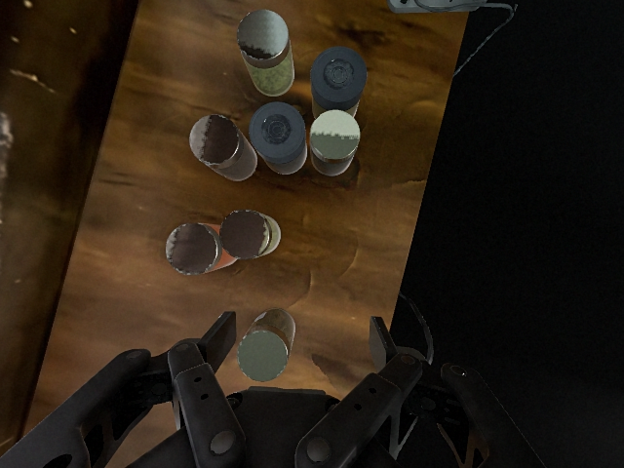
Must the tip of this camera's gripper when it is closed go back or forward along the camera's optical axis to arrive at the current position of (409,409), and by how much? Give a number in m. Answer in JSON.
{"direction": "back", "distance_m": 0.066}

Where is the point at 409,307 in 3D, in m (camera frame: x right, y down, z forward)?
(0.459, 0.348, 1.078)

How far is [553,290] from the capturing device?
1026 millimetres

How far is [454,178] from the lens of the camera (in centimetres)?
107.6

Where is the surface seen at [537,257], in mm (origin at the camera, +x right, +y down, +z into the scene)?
(1025, 108, 1036)

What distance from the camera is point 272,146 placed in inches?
12.65

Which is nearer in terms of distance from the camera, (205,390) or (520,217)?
(205,390)

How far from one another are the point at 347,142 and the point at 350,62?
11.4 centimetres

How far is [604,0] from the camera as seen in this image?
1039 millimetres

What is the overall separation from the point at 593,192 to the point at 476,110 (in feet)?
2.065

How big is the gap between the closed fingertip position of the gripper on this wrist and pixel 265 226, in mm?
177

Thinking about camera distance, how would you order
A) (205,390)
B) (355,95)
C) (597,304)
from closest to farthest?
1. (205,390)
2. (355,95)
3. (597,304)

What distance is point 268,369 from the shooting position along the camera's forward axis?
0.310 metres

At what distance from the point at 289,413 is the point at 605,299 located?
1.620m

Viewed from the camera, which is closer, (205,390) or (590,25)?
(205,390)

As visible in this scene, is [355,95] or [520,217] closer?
[355,95]

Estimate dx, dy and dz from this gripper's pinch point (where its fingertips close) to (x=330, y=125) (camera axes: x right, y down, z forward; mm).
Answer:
(31, -212, 159)

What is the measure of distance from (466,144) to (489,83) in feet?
1.011

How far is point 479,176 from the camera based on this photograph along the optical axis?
3.499 ft

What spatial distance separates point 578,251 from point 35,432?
62.71 inches

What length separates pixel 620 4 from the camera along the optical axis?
1.033 metres

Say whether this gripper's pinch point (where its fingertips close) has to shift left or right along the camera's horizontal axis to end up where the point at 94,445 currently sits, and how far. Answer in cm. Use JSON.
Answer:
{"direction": "left", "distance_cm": 7.0}

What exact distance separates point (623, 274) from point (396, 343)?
3.387 feet

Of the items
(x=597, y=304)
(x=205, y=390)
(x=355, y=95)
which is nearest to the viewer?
(x=205, y=390)

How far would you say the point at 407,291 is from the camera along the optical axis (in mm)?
1081

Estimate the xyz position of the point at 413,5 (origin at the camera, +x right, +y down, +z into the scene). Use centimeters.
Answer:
(17.8, -40.0, 39.9)

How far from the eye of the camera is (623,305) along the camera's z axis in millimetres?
1000
